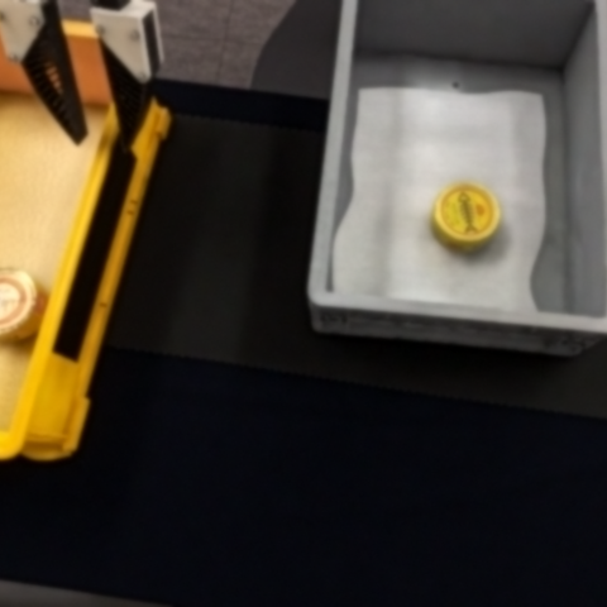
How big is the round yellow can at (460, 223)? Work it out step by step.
Real size ≈ 7.9 cm
Opposite edges: (448, 248), (480, 185)
Apparent size = √((480 − 448)² + (248 − 185)²) = 71 px
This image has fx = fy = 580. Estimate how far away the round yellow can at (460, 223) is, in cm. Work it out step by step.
Depth = focal length × real size ÷ apparent size = 580 × 7.9 ÷ 71 = 64.5 cm
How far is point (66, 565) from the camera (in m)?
0.573
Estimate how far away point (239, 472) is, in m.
0.601
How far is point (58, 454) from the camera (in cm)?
59.5
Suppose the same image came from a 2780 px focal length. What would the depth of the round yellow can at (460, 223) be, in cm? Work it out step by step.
Depth = focal length × real size ÷ apparent size = 2780 × 7.9 ÷ 71 = 309.3 cm
